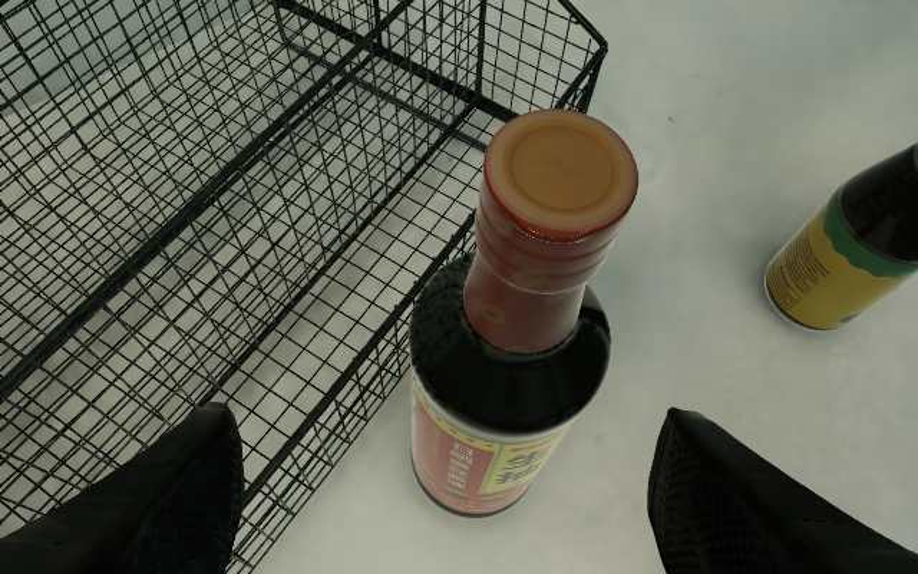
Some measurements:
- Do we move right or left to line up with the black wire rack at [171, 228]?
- left
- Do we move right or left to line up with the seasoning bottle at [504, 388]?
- right
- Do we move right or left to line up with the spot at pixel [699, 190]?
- right
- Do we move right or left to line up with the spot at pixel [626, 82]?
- right
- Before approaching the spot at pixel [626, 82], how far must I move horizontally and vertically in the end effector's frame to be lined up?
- 13.3 cm right, 2.7 cm up
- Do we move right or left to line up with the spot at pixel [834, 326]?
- right
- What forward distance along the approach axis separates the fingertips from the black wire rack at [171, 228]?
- around 12.1 cm
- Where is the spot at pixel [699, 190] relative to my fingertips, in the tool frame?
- 16.9 cm right, 3.5 cm down, 32.9 cm forward
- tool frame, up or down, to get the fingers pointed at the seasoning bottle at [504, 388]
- down
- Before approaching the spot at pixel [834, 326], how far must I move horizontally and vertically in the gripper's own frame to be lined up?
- 22.2 cm right, 9.2 cm down
